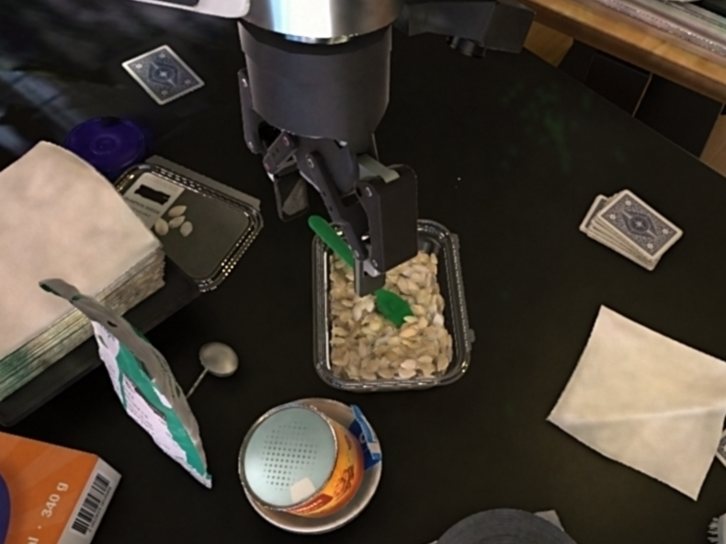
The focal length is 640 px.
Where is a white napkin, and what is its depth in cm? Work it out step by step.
Location: (657, 392)
Opposite edges: (577, 365), (721, 435)
Apparent span = sqrt((721 - 577)^2 + (435 - 365)^2) = 160 px
True span ≈ 16.4 cm
Distance from the camera = focal length * true span / apparent span = 640 * 16.4 / 160 = 65.6 cm
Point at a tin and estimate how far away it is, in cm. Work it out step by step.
Location: (277, 457)
Opposite edges: (246, 435), (357, 491)
Apparent span = sqrt((357 - 246)^2 + (491 - 435)^2) = 124 px
True span ≈ 10.2 cm
Distance from the camera = focal length * true span / apparent span = 640 * 10.2 / 124 = 52.6 cm
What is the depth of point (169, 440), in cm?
50.5
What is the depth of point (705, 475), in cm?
64.3
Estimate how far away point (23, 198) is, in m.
0.595
